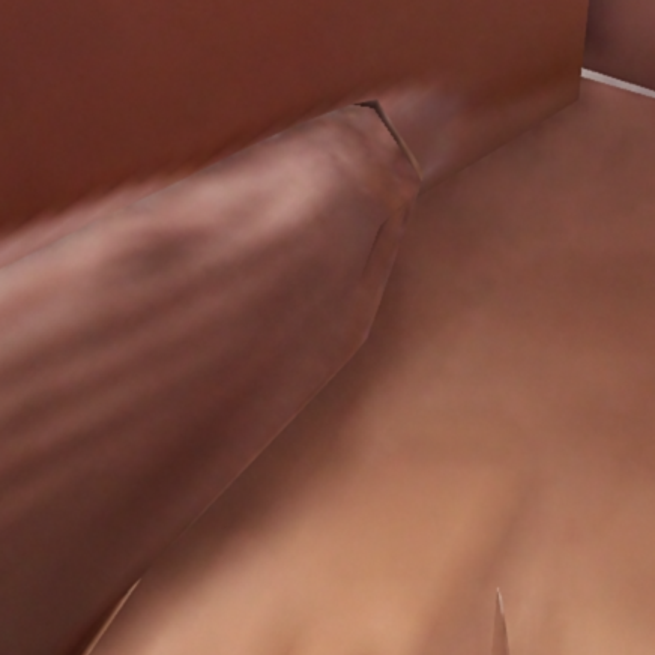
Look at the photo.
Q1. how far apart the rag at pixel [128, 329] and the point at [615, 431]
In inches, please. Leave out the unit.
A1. 3.6

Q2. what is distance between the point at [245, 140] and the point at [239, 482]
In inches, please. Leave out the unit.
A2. 2.5

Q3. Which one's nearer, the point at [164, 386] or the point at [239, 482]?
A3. point at [164, 386]

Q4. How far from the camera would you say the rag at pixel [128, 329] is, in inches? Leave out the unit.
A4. 6.9

